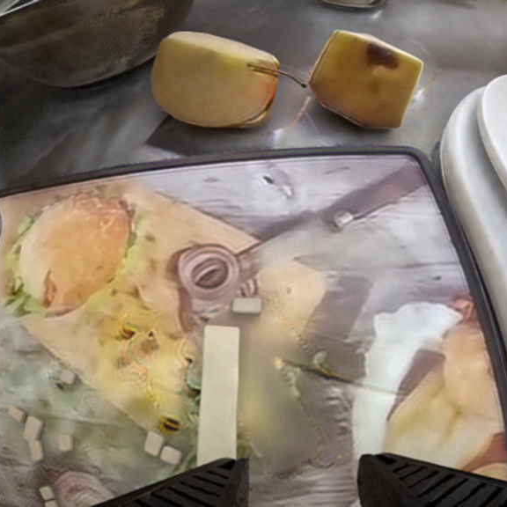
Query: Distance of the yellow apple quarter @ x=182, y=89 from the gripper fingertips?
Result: approx. 16 centimetres
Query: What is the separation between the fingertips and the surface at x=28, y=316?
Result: approx. 12 centimetres
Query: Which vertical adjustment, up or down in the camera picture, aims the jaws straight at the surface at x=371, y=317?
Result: up
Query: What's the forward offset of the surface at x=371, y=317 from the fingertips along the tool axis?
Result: approx. 5 centimetres
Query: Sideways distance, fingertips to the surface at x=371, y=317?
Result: right 3 centimetres
